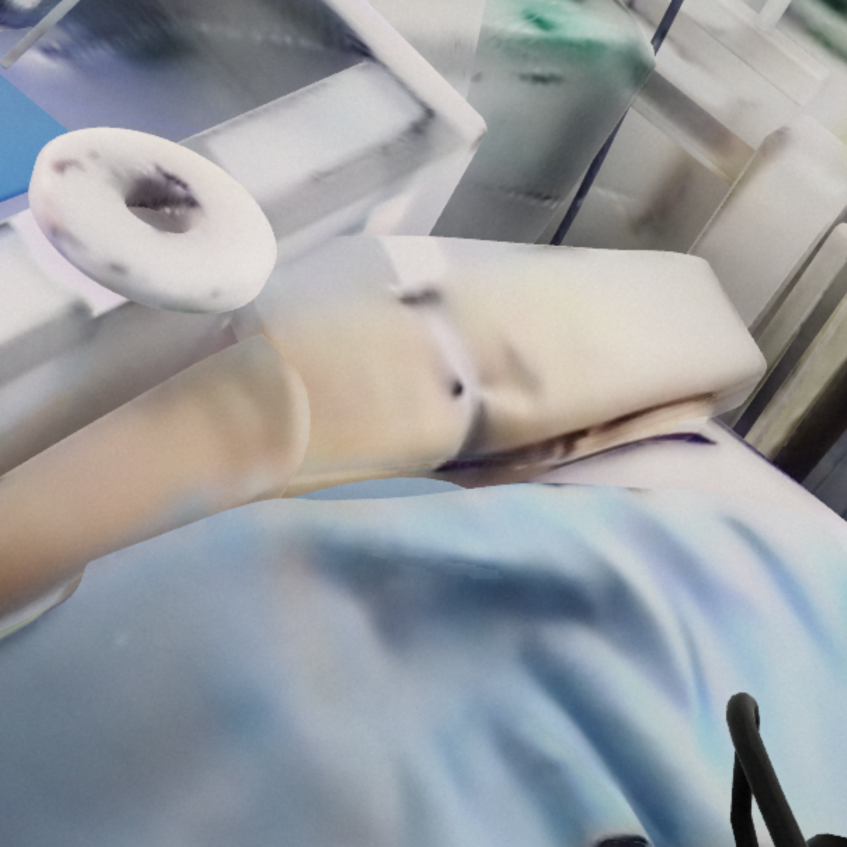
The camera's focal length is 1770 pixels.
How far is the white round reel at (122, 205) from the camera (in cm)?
82.3
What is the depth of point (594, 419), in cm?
115.6
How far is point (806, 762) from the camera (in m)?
1.061
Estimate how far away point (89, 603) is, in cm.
79.8
